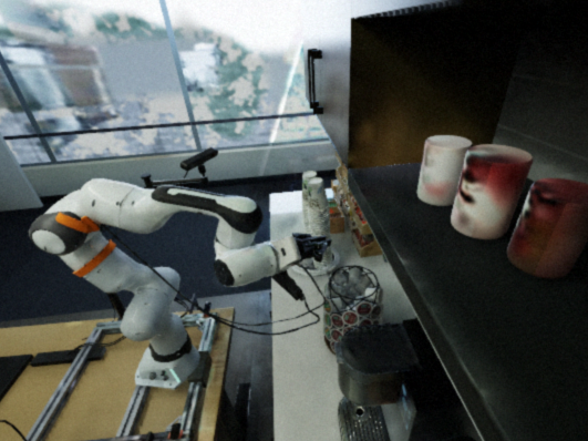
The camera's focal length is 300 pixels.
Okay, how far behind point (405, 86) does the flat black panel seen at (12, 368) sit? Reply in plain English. The extra depth of the flat black panel seen at (12, 368) over point (405, 86) is 0.586 meters.
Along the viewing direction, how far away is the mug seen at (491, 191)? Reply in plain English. The mug seen at (491, 191) lies at roughly 0.399 meters from the camera.
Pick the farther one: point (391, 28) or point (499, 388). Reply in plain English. Of the two, point (391, 28) and point (499, 388), the farther is point (391, 28).
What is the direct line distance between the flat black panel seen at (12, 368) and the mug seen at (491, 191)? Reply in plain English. distance from the flat black panel seen at (12, 368) to the mug seen at (491, 191) is roughly 1.676 meters
